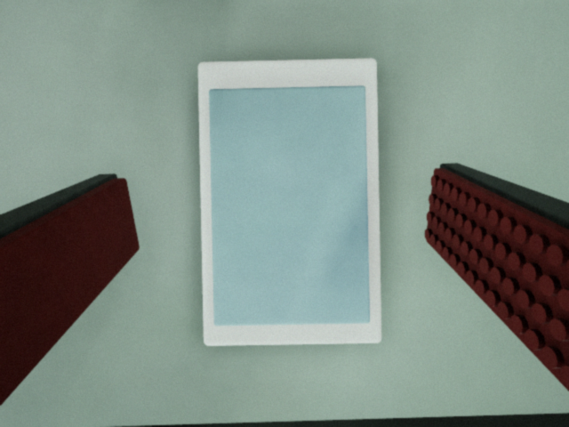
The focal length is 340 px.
Can u tell how long the light blue flat rectangle near (268, 178) is
[A] 156 mm
[B] 84 mm

[B] 84 mm

Give me the width of the light blue flat rectangle near (268, 178), please.
[A] 55 mm
[B] 99 mm
[C] 31 mm
[D] 17 mm

[A] 55 mm

